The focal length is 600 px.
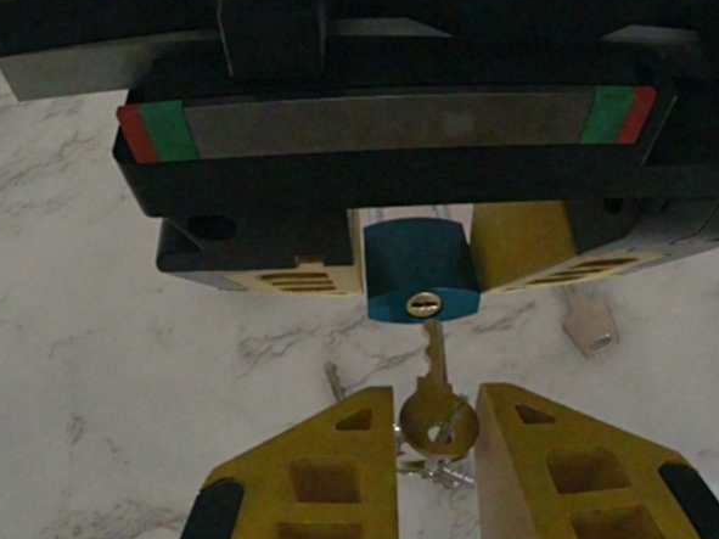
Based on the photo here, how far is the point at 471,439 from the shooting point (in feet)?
0.315

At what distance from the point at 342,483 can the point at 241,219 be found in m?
0.044

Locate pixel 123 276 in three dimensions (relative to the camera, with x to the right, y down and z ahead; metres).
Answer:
(-0.106, 0.005, 0.254)

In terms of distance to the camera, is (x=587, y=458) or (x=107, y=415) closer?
(x=587, y=458)

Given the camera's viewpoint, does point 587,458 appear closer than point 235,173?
No

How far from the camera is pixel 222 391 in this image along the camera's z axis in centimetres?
23.8

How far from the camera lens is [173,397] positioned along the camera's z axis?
0.779 ft

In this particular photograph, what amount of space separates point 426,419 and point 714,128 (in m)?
0.064

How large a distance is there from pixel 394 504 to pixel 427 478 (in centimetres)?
16.6

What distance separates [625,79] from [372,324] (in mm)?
207

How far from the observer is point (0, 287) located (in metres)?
0.253

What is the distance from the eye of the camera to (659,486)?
0.227 feet

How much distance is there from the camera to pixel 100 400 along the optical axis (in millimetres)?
237

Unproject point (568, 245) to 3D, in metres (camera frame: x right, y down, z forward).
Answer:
(0.029, -0.003, 0.078)

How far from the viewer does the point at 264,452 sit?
81 mm

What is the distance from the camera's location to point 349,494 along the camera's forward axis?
0.088 metres

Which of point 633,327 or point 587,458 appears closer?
point 587,458
